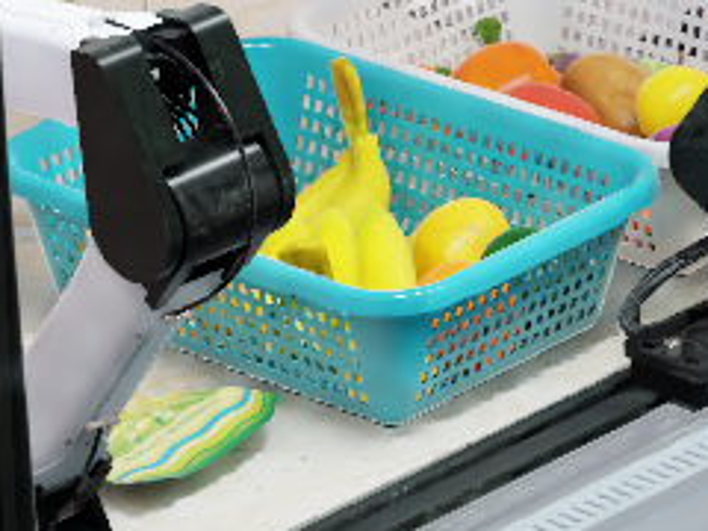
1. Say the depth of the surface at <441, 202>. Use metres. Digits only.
4.65
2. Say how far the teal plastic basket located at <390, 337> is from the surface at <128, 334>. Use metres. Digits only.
0.47
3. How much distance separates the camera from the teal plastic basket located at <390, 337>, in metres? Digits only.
4.40
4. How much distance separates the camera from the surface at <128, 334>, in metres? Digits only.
3.96
